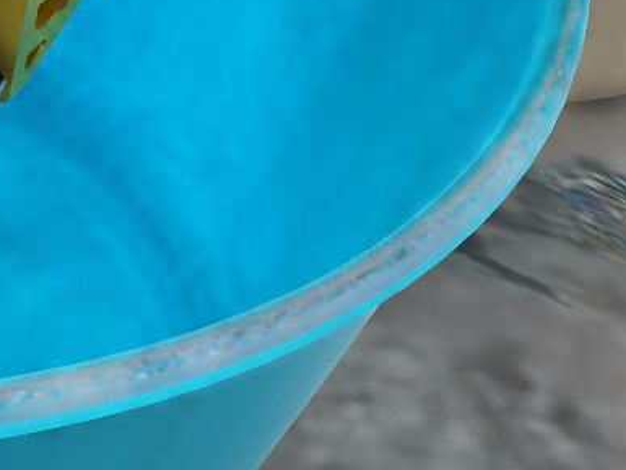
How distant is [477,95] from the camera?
16.48 inches

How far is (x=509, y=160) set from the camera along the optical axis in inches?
14.25

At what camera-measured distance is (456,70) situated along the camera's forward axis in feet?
1.434

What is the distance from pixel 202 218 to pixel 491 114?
138 mm

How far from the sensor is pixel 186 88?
0.530m

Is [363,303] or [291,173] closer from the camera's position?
[363,303]

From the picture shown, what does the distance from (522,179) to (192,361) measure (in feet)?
0.883

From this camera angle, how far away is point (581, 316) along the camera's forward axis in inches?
21.46

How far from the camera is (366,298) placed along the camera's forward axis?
0.337m

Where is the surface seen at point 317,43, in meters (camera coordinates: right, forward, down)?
(0.001, 0.495, -0.040)

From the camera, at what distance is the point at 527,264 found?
0.555 metres

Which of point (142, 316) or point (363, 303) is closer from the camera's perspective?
point (363, 303)

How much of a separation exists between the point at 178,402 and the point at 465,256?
21.9 centimetres

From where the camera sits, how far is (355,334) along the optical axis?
0.393 metres

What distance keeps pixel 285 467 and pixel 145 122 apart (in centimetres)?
9.1

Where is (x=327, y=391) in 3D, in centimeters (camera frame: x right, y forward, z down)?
(0.3, 51.3, 3.3)

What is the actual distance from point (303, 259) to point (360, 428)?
44mm

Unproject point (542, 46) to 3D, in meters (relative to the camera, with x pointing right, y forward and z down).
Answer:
(0.037, 0.389, -0.031)

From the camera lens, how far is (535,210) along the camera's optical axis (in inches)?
22.45

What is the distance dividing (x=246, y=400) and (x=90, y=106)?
7.80 inches
